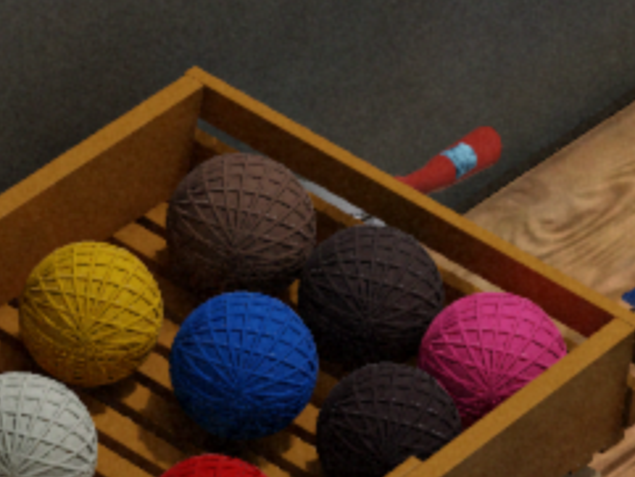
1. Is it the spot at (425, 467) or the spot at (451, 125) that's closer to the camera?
The spot at (425, 467)
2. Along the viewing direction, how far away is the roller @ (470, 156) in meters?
Around 4.58 m
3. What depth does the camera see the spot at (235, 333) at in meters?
Around 4.08 m
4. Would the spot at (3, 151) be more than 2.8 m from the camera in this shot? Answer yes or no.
Yes
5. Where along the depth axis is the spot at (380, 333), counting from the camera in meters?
Around 4.14 m
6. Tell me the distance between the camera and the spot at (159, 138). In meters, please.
Around 4.26 m
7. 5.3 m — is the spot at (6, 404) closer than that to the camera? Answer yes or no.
Yes
